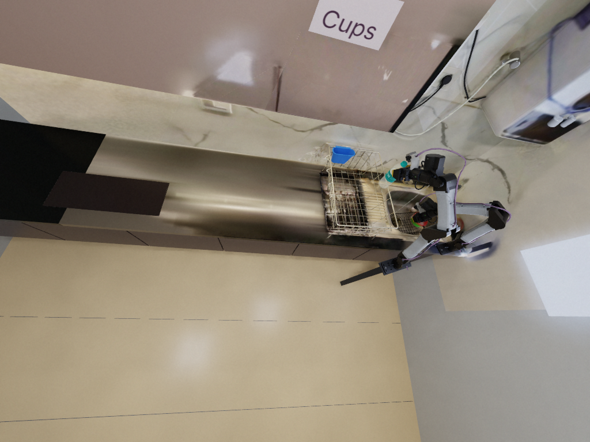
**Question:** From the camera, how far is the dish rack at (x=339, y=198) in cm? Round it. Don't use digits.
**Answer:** one hundred thirty-seven centimetres

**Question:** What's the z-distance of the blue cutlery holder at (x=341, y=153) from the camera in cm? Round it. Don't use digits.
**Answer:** one hundred thirty-six centimetres

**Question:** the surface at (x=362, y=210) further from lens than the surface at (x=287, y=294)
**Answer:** no

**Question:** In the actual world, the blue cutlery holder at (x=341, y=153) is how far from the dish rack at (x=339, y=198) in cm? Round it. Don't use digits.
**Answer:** twenty-nine centimetres

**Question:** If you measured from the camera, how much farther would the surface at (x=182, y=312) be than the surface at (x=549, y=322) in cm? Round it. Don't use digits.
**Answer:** seventy-two centimetres

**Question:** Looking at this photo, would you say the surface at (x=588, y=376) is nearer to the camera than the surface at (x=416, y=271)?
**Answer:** yes

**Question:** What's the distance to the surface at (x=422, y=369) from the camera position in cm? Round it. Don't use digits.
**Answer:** one hundred seventy-three centimetres

